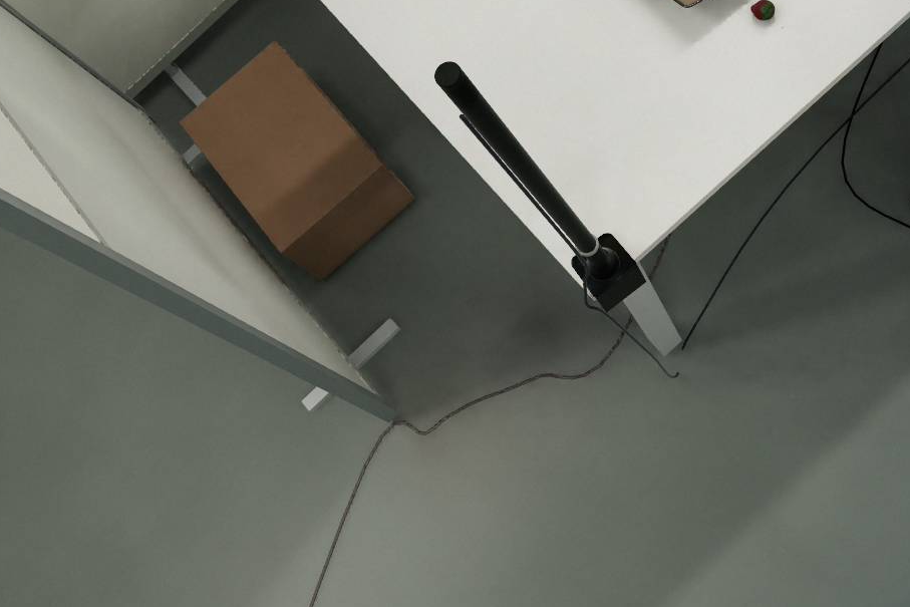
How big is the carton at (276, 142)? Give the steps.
Actual size ≈ 47.0 cm
Opposite edges: (224, 83), (364, 243)
Size in the image = sqrt((364 - 224)^2 + (243 - 83)^2) = 213 px
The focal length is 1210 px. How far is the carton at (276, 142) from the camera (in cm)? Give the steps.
Depth = focal length * actual size / size in the image = 1210 * 47.0 / 213 = 267.0 cm
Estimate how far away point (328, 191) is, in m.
2.54
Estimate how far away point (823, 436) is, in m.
2.36
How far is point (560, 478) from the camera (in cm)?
244.6
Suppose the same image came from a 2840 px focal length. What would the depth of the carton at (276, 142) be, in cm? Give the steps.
Depth = focal length * actual size / size in the image = 2840 * 47.0 / 213 = 626.7 cm
